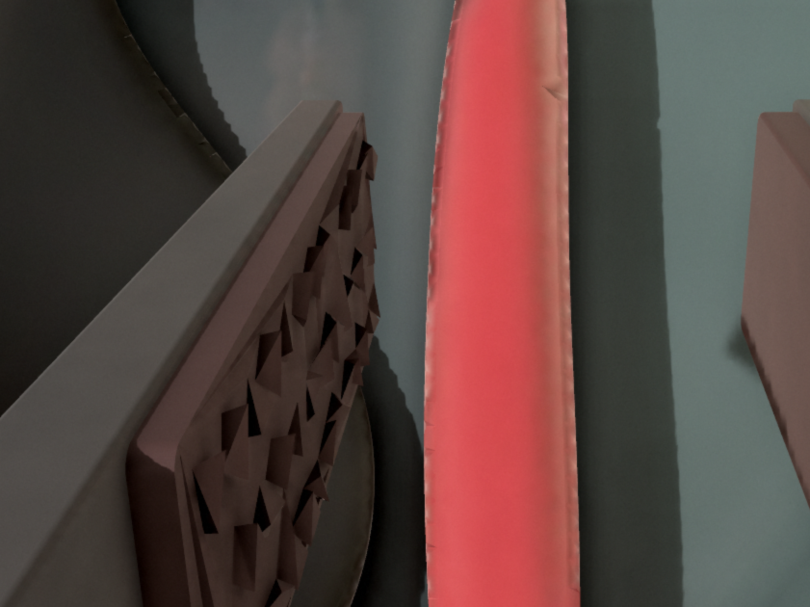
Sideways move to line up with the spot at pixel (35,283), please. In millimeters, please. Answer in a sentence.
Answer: The side-to-side move that centers the gripper on the spot at pixel (35,283) is 69 millimeters left.
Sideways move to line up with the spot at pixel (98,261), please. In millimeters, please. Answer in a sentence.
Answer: The side-to-side move that centers the gripper on the spot at pixel (98,261) is 61 millimeters left.
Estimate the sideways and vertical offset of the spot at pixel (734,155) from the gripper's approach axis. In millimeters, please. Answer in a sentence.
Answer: To center the spot at pixel (734,155) on the tool axis, the gripper moves 26 millimeters right and 14 millimeters down.
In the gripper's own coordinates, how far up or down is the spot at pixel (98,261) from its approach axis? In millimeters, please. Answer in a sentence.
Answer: The TCP, moving up or down in the end effector's frame to center on the spot at pixel (98,261), needs to go 25 millimeters down.
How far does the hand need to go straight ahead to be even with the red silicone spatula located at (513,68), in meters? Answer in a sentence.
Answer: Along where the gripper points, the separation between its tips and the red silicone spatula located at (513,68) is 0.054 meters.
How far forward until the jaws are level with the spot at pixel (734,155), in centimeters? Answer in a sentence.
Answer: The remaining forward travel before the fingers are even with the spot at pixel (734,155) is 6.7 centimeters.
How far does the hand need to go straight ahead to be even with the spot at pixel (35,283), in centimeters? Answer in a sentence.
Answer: For the fingertips to be even with the spot at pixel (35,283), the arm must advance 4.7 centimeters.
